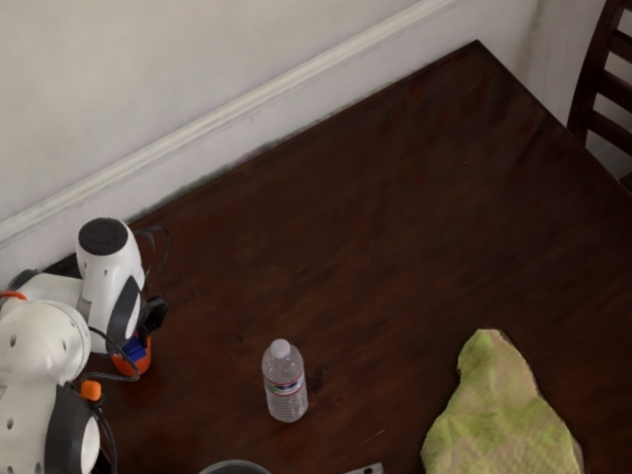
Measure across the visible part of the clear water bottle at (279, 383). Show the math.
Physical span ≈ 6.3 cm
Edge pixels: (264, 386), (305, 380)
Span in the image = √((305 − 264)² + (386 − 380)²) = 41 px
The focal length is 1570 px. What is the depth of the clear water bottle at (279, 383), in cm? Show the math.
Distance = focal length × physical span / span in the image = 1570 × 6.3 / 41 = 241.2 cm
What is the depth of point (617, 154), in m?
3.490
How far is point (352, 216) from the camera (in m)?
2.708
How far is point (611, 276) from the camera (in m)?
2.581
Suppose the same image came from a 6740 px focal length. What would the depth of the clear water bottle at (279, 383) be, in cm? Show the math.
Distance = focal length × physical span / span in the image = 6740 × 6.3 / 41 = 1035.7 cm
